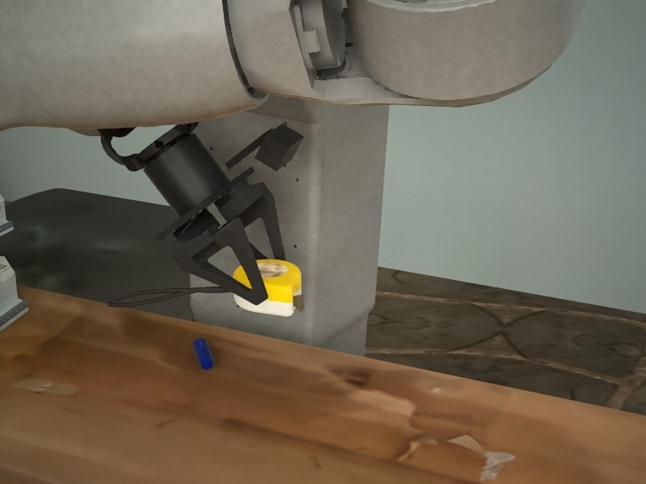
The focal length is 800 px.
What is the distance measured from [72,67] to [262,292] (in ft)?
1.033

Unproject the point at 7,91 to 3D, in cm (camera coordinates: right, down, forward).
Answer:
(-17.4, -8.3, 43.9)

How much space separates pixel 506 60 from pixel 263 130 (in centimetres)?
49.0

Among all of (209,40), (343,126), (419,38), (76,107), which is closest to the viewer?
(419,38)

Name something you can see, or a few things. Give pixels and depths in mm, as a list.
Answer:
- blue pen cap (207, 360): 767 mm

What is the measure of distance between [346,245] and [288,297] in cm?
23.8

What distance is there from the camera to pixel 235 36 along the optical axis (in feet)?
1.340

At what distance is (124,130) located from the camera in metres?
0.706

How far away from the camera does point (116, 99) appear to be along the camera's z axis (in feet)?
1.409

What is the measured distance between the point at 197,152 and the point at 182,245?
84 mm

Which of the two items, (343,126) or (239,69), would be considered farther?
(343,126)

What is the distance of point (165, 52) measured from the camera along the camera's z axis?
0.407 m

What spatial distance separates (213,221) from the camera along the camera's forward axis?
28.85 inches

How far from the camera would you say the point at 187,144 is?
69.0cm

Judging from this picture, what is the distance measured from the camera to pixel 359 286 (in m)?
0.972

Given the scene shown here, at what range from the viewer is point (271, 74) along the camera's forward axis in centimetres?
42.1

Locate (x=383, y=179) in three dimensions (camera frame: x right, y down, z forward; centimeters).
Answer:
(7.2, -7.5, 95.8)

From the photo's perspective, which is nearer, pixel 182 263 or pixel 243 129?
pixel 182 263
